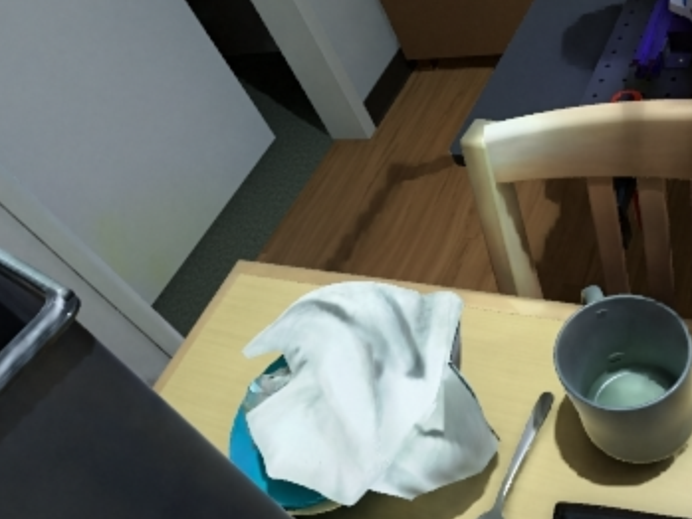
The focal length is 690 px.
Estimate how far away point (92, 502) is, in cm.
26.6
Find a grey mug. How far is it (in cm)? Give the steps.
Pixel: (623, 359)
Edge pixels: (619, 295), (630, 461)
Apparent size = √((630 − 619)² + (461 − 295)²) = 166 px
Real size ≈ 11.4 cm
Distance from the camera = focal length × real size / apparent size = 690 × 11.4 / 166 = 47.4 cm
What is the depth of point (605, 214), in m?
0.65
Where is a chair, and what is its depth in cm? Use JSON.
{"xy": [635, 135], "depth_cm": 58.3}
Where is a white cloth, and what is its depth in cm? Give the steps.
Pixel: (391, 391)
Edge pixels: (334, 283), (389, 494)
Apparent size = √((389 − 334)² + (494 − 283)²) = 218 px
Real size ≈ 15.6 cm
Distance from the camera = focal length × real size / apparent size = 690 × 15.6 / 218 = 49.4 cm
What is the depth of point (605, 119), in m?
0.59
